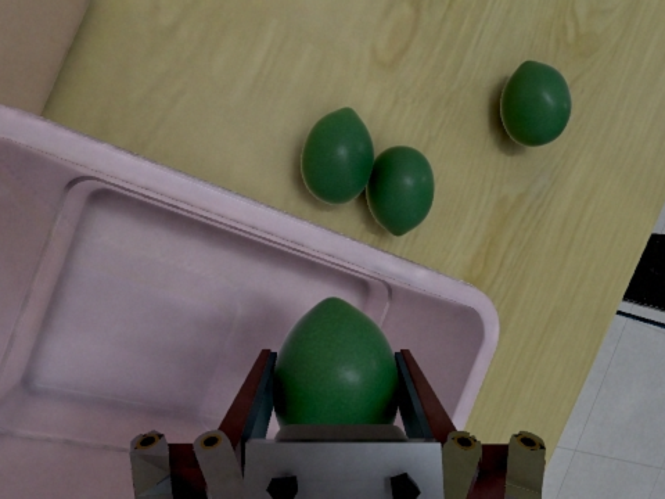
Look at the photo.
The green lime at pixel (399, 212) lies at roughly 11.4 inches from the camera.
Point (414, 372) is at a depth of 6.1 inches.
The nearer to the camera, of point (492, 182) and point (604, 297), is point (492, 182).
